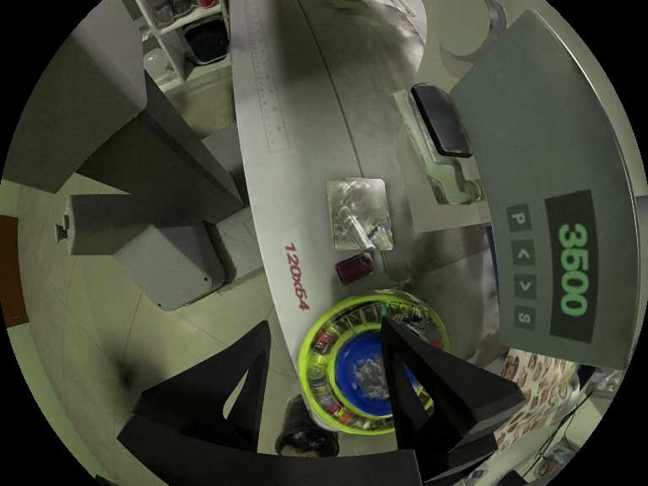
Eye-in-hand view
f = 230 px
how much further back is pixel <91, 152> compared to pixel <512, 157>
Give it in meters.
0.048 meters
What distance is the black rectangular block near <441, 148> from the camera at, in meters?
0.091 meters
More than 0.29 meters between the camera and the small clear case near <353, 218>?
no
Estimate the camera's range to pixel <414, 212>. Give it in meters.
0.204 meters
